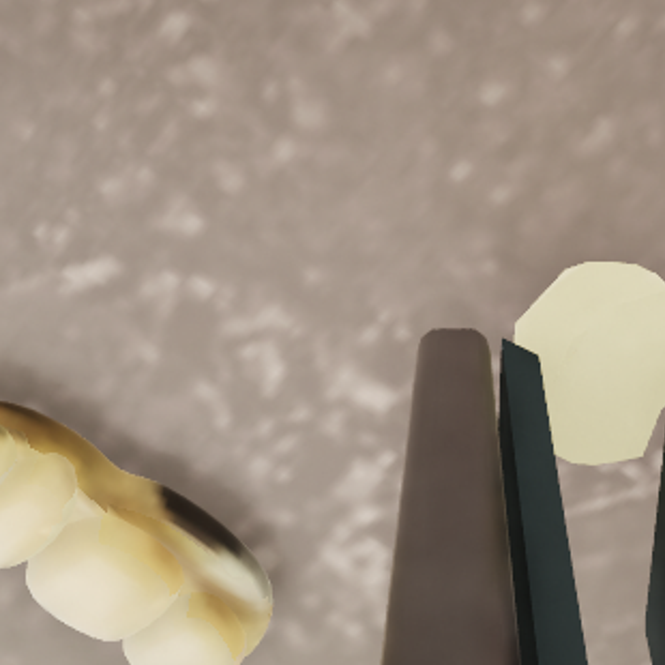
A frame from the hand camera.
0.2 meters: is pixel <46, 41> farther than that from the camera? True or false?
false
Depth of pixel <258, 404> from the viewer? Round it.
approx. 0.11 meters
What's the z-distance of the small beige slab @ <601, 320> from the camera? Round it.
approx. 0.07 meters
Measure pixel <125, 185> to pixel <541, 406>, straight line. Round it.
approx. 0.05 meters
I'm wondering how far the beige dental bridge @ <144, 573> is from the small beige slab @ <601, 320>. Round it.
approx. 0.05 meters
